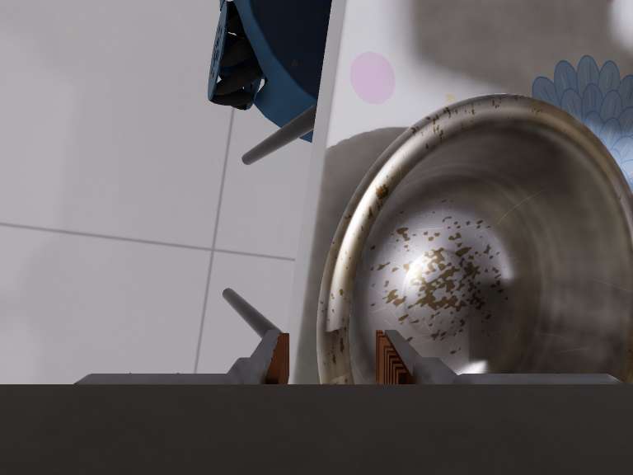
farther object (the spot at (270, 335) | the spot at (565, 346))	the spot at (565, 346)
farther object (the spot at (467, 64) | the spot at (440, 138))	the spot at (467, 64)
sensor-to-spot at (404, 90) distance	0.209 m
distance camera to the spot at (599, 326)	0.215 m
